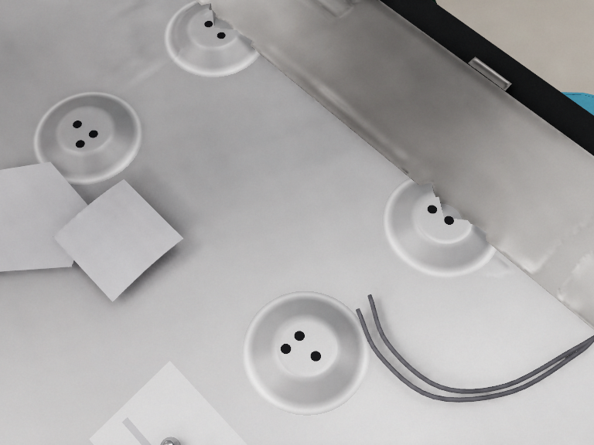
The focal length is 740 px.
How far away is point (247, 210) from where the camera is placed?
25.7 centimetres

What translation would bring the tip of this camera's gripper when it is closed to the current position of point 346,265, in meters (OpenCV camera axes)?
(0.017, 0.010, 0.172)

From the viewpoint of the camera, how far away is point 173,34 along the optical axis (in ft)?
0.946

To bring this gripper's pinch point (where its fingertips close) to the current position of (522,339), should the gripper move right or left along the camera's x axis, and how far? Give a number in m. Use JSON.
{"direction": "right", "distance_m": 0.073}

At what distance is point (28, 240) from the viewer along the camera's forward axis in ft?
0.813

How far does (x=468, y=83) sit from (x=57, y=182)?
0.509ft

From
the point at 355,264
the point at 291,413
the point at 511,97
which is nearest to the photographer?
the point at 291,413

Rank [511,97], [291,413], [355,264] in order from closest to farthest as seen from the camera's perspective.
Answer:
[291,413]
[355,264]
[511,97]

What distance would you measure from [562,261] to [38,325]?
0.571 ft

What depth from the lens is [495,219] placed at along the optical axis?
0.839 feet

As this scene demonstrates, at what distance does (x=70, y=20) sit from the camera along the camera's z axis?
0.961 feet

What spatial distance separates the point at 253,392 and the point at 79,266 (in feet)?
0.239

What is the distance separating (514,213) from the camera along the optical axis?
0.257 metres

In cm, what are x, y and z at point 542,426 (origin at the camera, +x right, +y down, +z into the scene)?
(7.4, 6.2, 22.7)

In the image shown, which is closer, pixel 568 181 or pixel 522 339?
pixel 522 339

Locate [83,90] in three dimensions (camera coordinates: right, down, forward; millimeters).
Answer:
(-81, -50, 278)

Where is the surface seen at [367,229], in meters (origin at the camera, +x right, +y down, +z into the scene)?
(0.024, 0.003, 0.255)

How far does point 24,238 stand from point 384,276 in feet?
0.402

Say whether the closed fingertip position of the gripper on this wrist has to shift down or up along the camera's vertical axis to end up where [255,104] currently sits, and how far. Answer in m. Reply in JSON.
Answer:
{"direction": "up", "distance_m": 0.049}

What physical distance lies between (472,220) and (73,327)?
13.8 centimetres

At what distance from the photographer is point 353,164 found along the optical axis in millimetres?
266

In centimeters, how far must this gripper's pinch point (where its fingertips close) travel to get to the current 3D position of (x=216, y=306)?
16.9

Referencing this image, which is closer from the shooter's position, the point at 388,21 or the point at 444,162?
the point at 444,162

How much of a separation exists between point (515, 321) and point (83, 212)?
147 millimetres

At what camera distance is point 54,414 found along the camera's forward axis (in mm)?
226

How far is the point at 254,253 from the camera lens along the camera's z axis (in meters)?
0.250

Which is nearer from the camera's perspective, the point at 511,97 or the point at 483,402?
the point at 483,402
